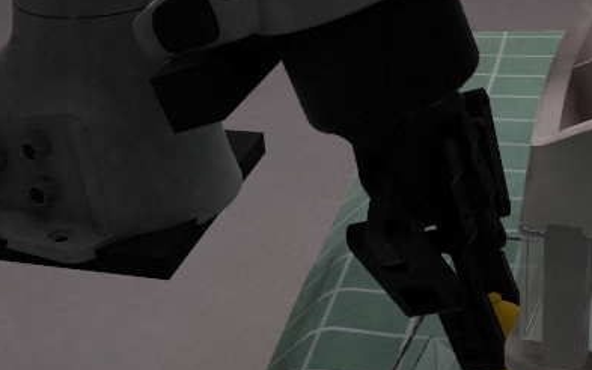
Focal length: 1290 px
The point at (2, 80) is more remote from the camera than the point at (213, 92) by 26 centimeters.
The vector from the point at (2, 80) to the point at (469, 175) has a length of 34 centimeters.
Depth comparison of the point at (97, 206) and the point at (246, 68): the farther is the point at (97, 206).
